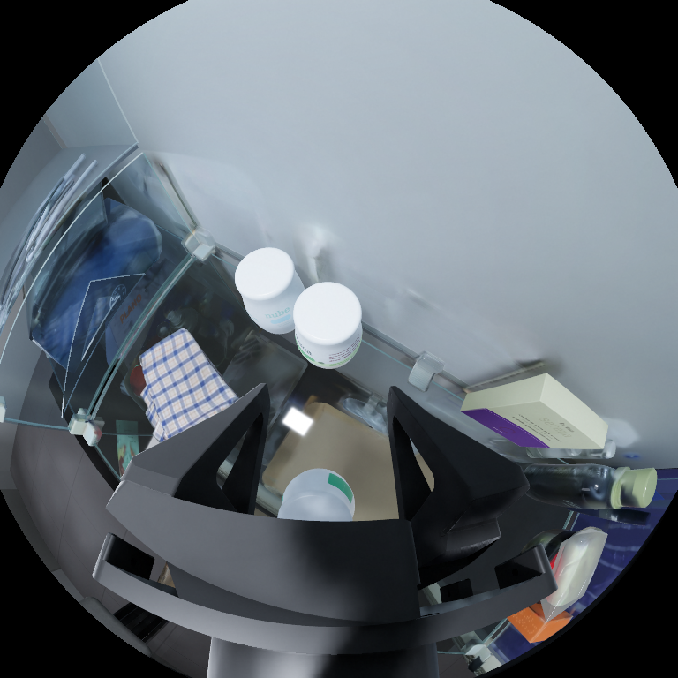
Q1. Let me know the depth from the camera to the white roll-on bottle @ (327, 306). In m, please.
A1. 0.167 m

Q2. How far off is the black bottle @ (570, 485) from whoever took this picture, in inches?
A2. 5.1 in

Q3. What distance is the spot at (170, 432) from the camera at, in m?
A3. 0.206 m

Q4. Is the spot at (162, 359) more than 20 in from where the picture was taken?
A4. no

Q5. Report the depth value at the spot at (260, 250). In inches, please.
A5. 7.2 in

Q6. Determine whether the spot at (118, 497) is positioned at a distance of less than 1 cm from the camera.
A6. no

